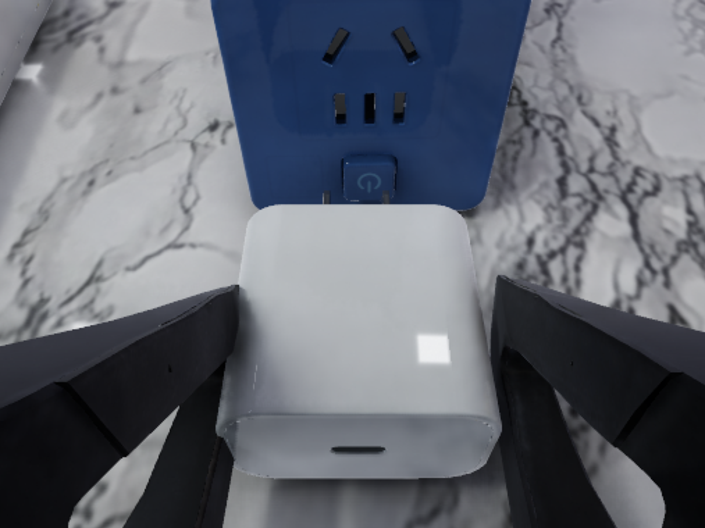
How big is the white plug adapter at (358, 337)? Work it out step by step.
Physical size ≈ 4.8 cm
Edges: (358, 204), (358, 477)
Size in the image = 477 − 204 = 273 px
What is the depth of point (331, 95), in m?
0.118
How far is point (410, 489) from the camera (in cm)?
10.6
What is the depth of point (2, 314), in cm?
13.1
